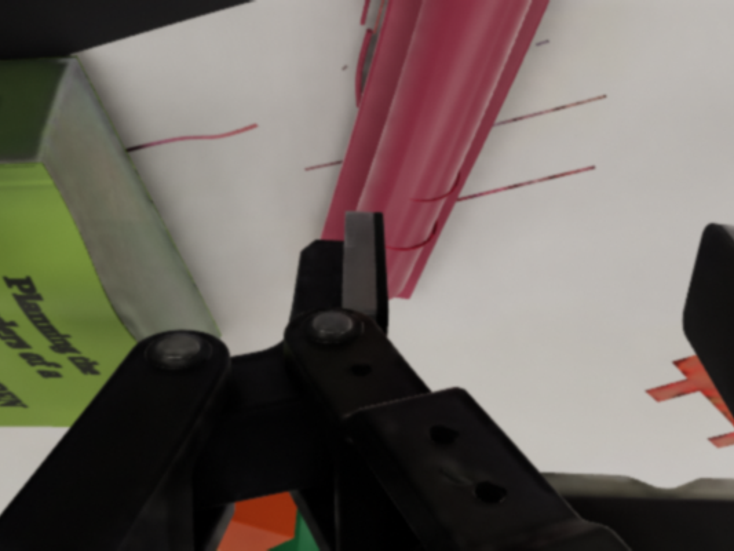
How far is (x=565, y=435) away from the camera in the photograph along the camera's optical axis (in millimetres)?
508

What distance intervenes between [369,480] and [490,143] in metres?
0.236

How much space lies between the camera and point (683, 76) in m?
0.293

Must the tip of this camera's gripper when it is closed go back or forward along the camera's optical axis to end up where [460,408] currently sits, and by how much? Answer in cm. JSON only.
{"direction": "back", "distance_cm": 7.2}

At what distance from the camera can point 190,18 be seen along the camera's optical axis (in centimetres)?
28.2

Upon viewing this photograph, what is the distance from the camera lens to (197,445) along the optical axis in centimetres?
10.2

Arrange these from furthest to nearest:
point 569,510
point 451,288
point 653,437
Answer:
1. point 653,437
2. point 451,288
3. point 569,510

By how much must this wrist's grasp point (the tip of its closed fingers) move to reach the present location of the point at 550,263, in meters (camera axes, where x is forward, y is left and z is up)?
(0.212, -0.044, 0.001)

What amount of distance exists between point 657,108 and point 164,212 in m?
0.186

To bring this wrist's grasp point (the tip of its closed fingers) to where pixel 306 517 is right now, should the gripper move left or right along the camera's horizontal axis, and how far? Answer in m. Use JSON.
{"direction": "left", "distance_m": 0.037}

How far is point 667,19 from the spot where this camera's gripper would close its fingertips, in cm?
14.3

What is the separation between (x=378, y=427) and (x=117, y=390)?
0.103ft

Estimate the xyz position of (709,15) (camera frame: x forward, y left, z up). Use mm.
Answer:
(273, -100, 76)

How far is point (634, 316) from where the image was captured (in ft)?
1.335

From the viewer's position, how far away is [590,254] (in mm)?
372

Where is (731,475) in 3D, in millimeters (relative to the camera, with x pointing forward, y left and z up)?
(541, -211, -116)

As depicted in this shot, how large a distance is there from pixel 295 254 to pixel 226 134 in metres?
0.072

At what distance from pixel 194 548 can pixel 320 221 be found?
258 mm

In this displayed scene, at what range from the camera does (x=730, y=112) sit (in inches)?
11.97

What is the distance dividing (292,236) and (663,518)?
0.291 meters

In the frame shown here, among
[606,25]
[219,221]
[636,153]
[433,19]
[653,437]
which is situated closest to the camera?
[433,19]

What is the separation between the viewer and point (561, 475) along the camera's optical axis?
97 mm

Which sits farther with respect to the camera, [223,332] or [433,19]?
[223,332]

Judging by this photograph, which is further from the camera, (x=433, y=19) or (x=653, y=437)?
(x=653, y=437)

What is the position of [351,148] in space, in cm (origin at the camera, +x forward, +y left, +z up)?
(31.8, 0.5, 4.3)

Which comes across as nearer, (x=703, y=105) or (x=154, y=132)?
(x=703, y=105)

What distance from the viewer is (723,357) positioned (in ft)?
0.486
